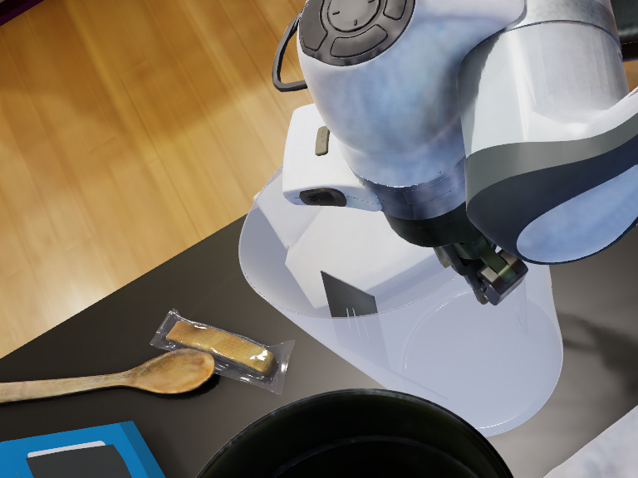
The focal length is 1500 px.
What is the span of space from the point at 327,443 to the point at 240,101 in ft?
5.073

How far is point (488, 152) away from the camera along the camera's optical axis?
2.619 ft

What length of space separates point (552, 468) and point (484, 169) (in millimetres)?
612

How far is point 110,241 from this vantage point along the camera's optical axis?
2605 mm

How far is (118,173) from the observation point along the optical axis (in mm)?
2673

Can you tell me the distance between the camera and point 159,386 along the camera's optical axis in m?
1.513

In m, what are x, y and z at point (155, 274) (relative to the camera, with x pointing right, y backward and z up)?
(-0.172, -1.591, -0.037)

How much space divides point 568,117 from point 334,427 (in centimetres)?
45.7

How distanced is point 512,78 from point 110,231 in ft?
6.142

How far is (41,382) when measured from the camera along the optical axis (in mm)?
1563

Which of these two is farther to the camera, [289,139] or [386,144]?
[289,139]

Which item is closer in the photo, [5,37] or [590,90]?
[590,90]

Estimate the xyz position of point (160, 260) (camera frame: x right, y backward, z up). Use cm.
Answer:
(-26.8, -255.0, -3.6)

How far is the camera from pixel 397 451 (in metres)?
1.183

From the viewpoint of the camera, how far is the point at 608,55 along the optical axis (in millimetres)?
818

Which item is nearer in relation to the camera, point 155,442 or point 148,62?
point 155,442

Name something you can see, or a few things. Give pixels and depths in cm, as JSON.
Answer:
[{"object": "wooden spoon", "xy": [155, 373], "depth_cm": 152.4}, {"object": "slotted metal utensil", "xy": [335, 289], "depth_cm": 119.7}, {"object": "wrapped snack bar", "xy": [231, 358], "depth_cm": 148.2}]

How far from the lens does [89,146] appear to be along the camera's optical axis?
2.726 m
